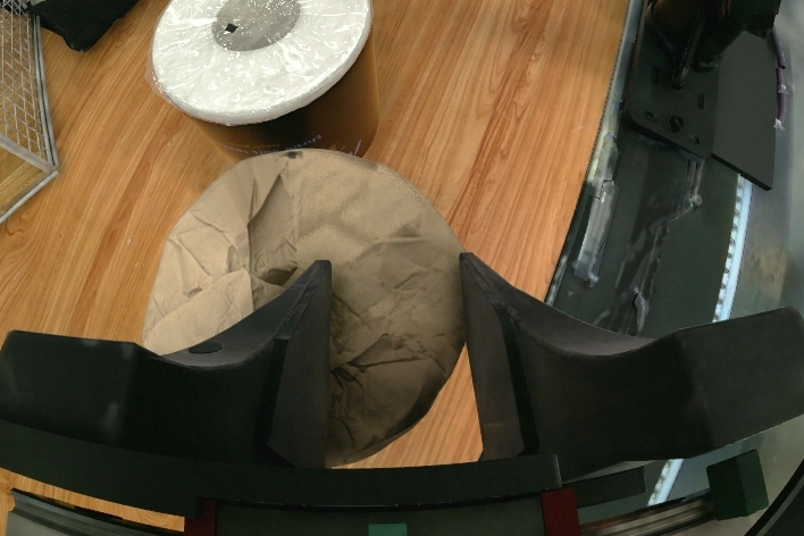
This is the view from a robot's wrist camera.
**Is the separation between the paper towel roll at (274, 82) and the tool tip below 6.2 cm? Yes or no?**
No

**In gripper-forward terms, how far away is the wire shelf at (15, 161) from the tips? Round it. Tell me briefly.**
About 12 cm.

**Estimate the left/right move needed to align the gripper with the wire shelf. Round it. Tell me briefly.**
Just about 29 cm left.

